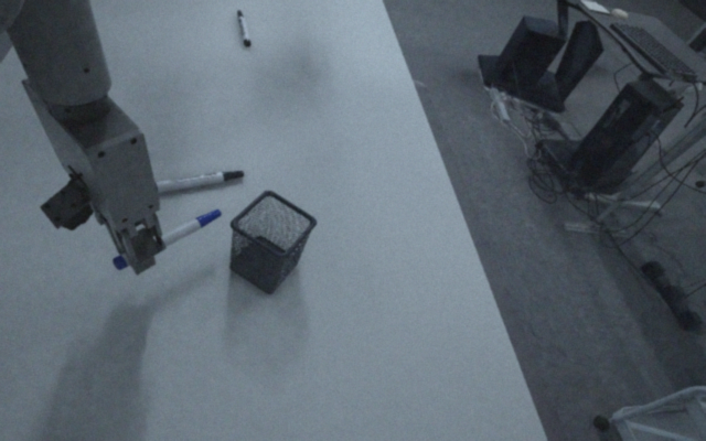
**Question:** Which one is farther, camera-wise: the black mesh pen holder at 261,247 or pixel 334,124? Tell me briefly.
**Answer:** For the black mesh pen holder at 261,247 versus pixel 334,124, the deeper object is pixel 334,124.

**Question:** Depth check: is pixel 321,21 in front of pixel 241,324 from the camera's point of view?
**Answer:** Nope.

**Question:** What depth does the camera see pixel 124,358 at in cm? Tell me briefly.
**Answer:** Pixel 124,358 is at a depth of 45.0 cm.

